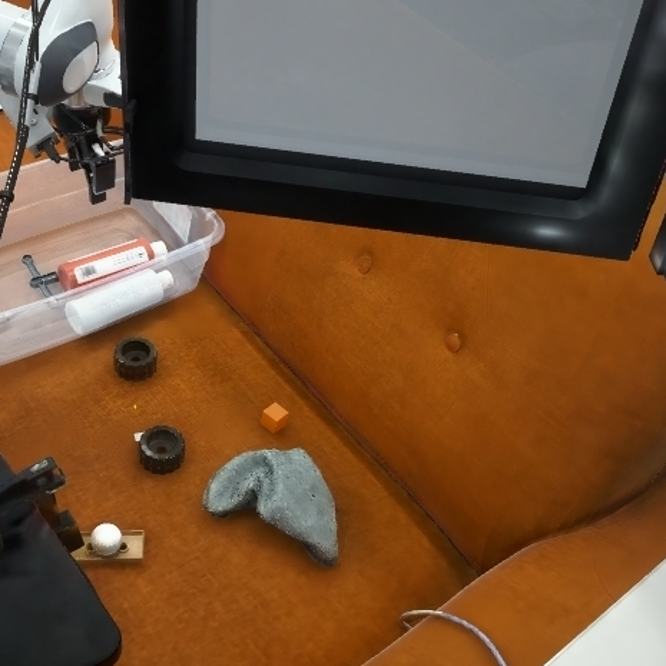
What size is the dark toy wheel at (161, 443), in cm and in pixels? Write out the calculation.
Actual size: about 6.5 cm
Edges: (161, 425), (161, 475)
Size in the image = 475 - 425 = 50 px
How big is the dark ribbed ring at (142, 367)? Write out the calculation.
Actual size: about 6.5 cm
Edges: (135, 336), (135, 382)
Size in the image = 382 - 336 = 46 px
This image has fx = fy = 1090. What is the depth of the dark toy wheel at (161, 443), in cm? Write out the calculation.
Distance = focal length * actual size / size in the image = 1090 * 6.5 / 50 = 141.7 cm
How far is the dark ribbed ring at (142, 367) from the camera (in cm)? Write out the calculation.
Distance = focal length * actual size / size in the image = 1090 * 6.5 / 46 = 154.0 cm
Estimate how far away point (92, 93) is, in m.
1.312
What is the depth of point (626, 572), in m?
1.186
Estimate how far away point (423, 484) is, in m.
1.356
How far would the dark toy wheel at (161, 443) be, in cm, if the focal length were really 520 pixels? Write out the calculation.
Distance = focal length * actual size / size in the image = 520 * 6.5 / 50 = 67.6 cm
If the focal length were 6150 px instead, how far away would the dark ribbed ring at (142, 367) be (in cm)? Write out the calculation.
Distance = focal length * actual size / size in the image = 6150 * 6.5 / 46 = 869.0 cm
